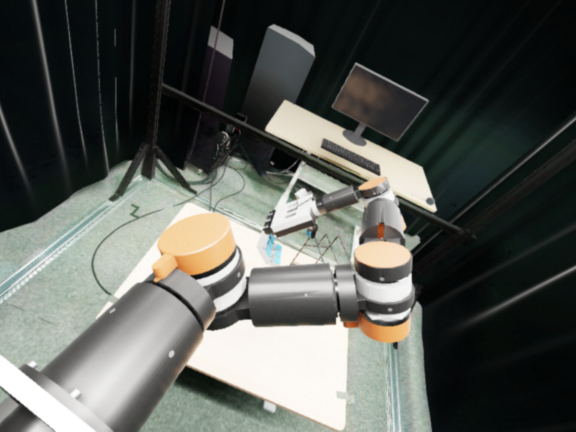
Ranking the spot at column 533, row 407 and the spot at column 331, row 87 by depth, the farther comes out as the spot at column 331, row 87.
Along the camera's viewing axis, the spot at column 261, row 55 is 2.16 meters out.
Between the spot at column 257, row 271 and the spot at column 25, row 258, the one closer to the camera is the spot at column 257, row 271.
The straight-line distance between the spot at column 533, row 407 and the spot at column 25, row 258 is 2.49 meters.
